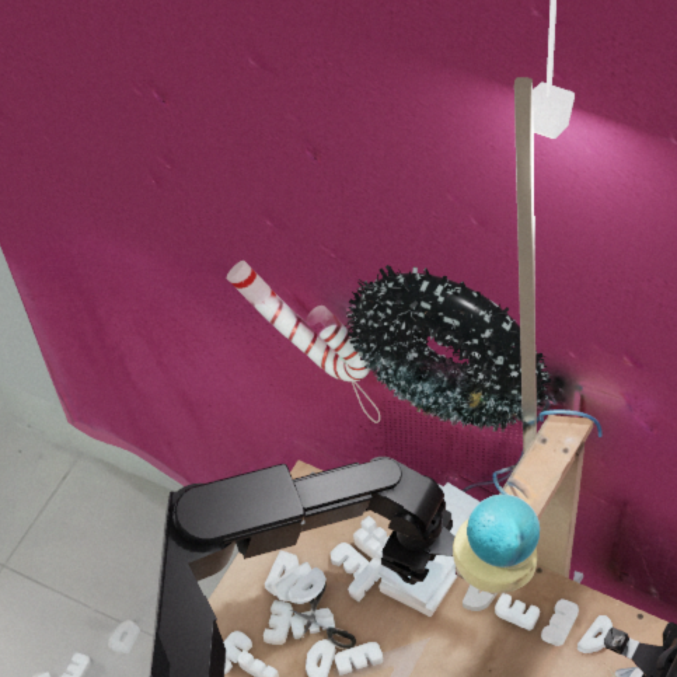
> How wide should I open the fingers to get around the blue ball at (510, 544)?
0.3ft
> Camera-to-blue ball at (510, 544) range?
6.4ft
